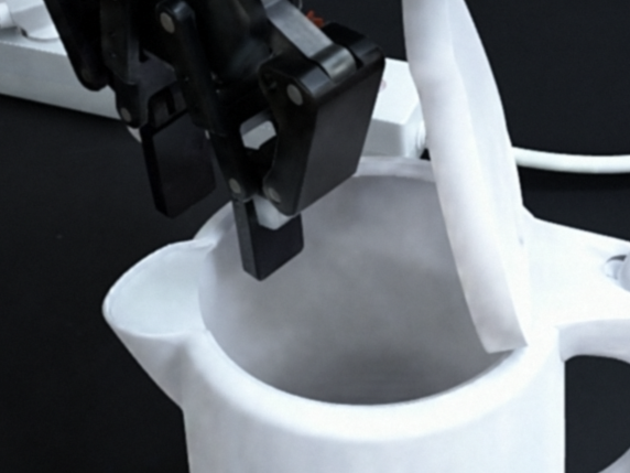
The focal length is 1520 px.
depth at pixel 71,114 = 83.0 cm.
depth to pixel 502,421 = 44.3 cm.
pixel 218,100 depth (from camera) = 43.7 cm.
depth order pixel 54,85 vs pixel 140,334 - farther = Pixel 54,85.
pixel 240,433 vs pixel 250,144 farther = Pixel 250,144.
